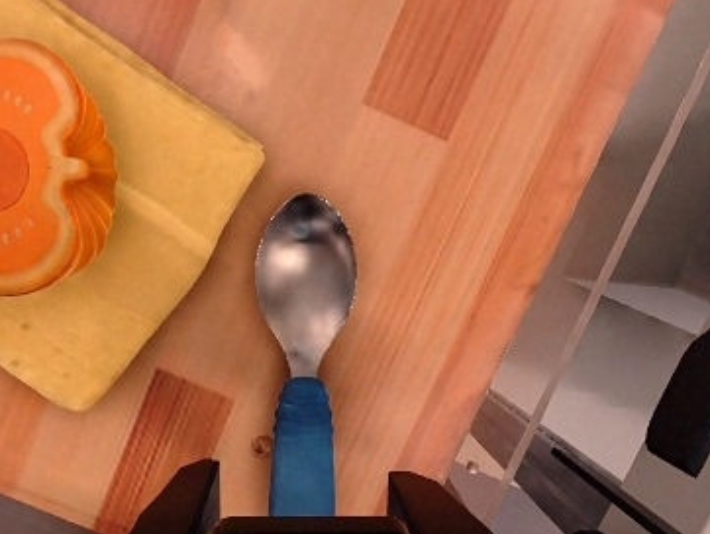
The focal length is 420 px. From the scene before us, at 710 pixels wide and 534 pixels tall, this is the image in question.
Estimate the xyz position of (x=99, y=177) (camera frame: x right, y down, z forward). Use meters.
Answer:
(-0.068, -0.024, 0.106)

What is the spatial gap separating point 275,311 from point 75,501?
0.099 meters

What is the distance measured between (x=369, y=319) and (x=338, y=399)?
0.030 metres

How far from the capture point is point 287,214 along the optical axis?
130 mm

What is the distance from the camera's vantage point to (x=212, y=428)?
0.138m

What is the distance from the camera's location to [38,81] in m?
0.095

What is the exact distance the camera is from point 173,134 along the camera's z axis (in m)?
0.125

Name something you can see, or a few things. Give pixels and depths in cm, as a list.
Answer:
- spoon [306, 246]: 13.6 cm

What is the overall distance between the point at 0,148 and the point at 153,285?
0.171 ft

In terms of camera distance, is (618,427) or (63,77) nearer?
(63,77)

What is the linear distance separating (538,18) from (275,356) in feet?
0.448

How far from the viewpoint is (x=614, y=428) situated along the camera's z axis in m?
0.515

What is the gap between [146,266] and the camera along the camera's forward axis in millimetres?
125

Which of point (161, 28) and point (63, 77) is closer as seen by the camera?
point (63, 77)

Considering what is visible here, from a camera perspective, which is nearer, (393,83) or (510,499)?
(393,83)

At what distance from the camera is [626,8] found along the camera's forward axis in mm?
152

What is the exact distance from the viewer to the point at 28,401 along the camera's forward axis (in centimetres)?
12.9

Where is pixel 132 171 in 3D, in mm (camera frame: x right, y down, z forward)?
(-68, -29, 124)
